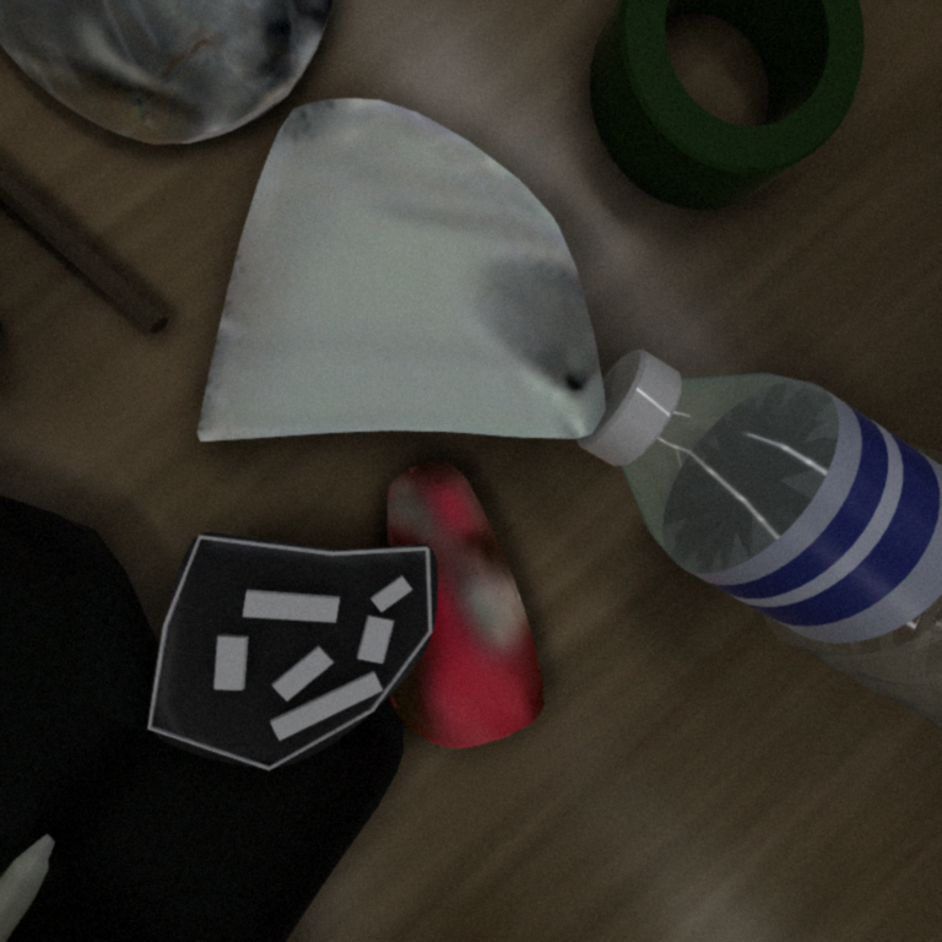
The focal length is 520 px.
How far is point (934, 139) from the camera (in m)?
0.161
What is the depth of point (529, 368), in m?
0.116
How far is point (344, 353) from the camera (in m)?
0.120
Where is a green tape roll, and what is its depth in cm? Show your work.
Pixel: (683, 144)
Edges: (591, 104), (850, 104)
Apparent size = 850 - 591 = 259 px
Physical size ≈ 6.5 cm
Depth = focal length · physical size / apparent size = 520 · 6.5 / 259 = 13.1 cm
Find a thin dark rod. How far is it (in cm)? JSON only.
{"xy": [98, 270], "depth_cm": 12.7}
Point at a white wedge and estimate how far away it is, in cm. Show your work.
Pixel: (429, 272)
Edges: (233, 270), (576, 267)
Apparent size = √((576 - 233)² + (270 - 267)²) = 343 px
Physical size ≈ 8.0 cm
Depth = focal length · physical size / apparent size = 520 · 8.0 / 343 = 12.1 cm
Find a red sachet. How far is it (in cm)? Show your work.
Pixel: (496, 661)
Edges: (411, 467), (480, 744)
Apparent size = √((480 - 411)² + (744 - 467)²) = 285 px
Physical size ≈ 7.7 cm
Depth = focal length · physical size / apparent size = 520 · 7.7 / 285 = 14.0 cm
